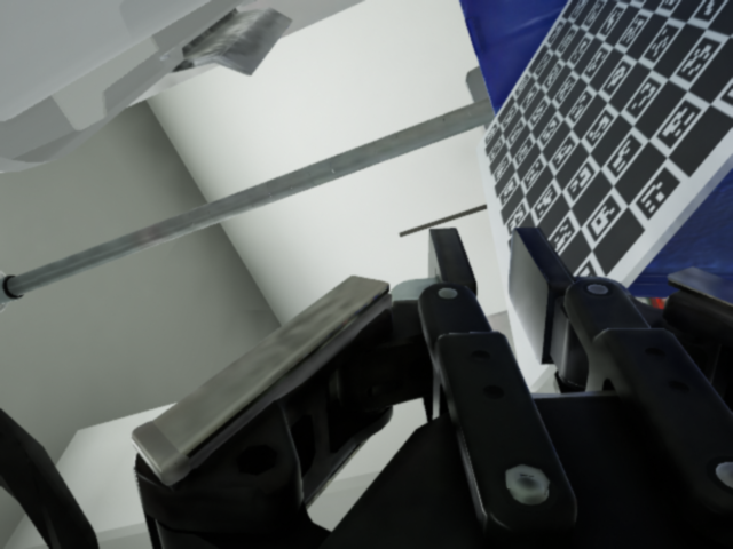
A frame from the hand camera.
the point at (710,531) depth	7.1cm
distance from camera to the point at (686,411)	8.4cm
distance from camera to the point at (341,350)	11.1cm
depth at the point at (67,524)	7.6cm
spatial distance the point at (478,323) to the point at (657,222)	10.6cm
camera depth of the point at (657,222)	19.0cm
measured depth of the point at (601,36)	32.2cm
